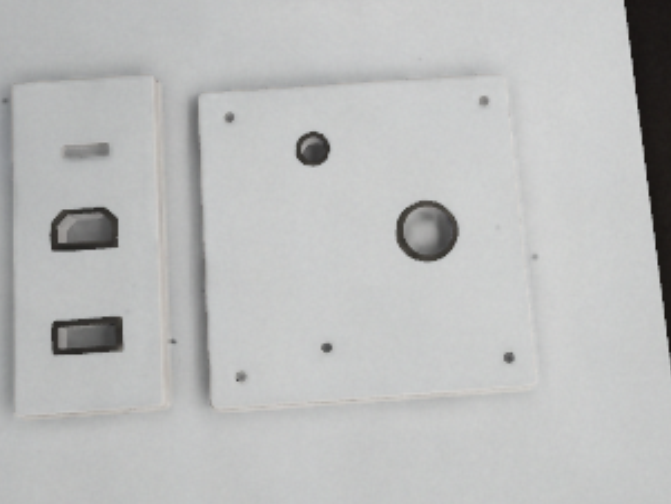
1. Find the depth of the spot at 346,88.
12.2 in
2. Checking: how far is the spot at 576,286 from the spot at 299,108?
4.6 in
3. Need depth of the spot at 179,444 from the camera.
11.8 in
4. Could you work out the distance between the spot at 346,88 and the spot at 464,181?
2.1 in
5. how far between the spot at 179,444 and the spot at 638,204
7.1 in
